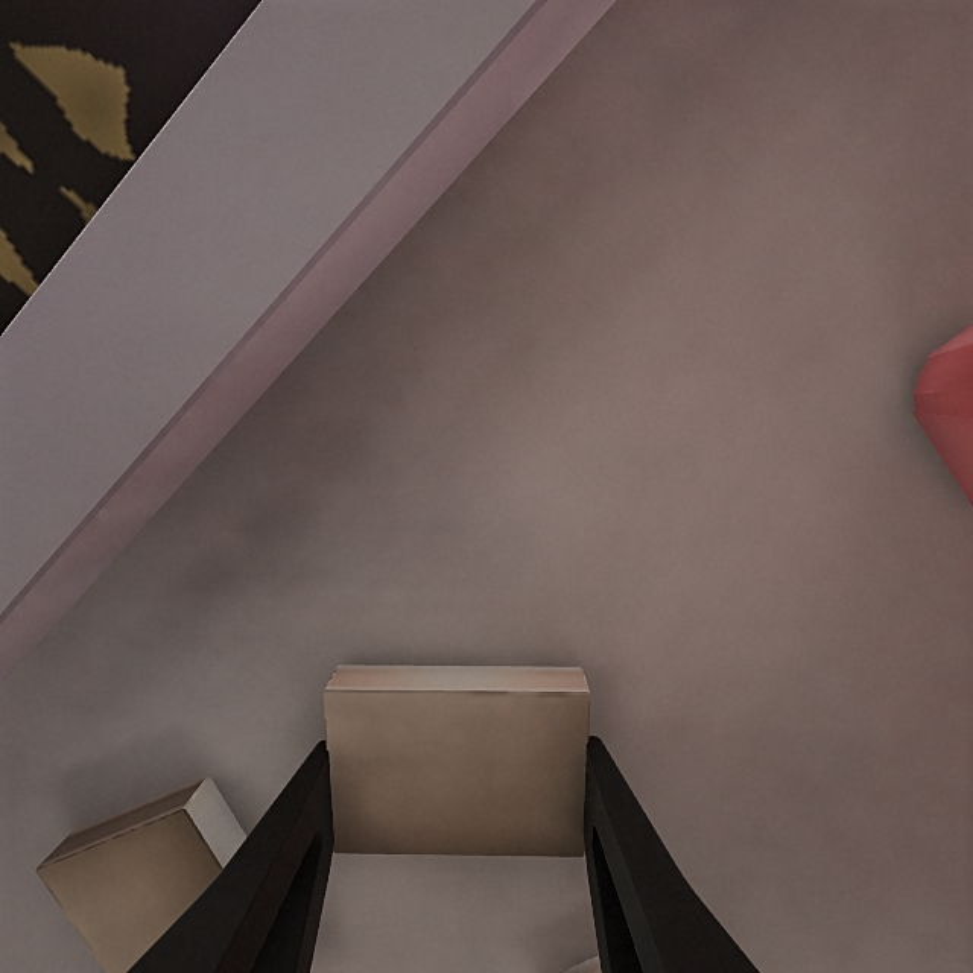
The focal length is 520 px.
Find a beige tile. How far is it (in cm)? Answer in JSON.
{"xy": [411, 788], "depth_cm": 10.4}
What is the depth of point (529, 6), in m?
0.049
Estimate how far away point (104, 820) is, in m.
0.118
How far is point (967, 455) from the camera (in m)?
0.091
